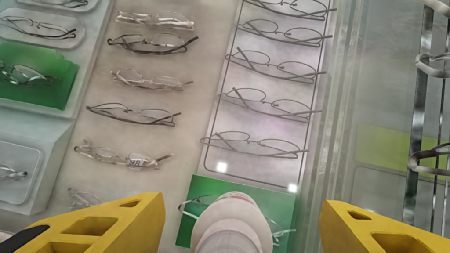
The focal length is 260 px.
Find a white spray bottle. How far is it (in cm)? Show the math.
Pixel: (226, 209)
Edges: (195, 222), (267, 222)
Size in pixels = 267 − 195 = 72 px
Actual size ≈ 2.4 cm
Distance = focal length × actual size / size in pixels = 260 × 2.4 / 72 = 8.7 cm
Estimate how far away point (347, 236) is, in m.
0.071
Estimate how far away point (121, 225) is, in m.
0.069
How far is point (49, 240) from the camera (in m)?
0.063
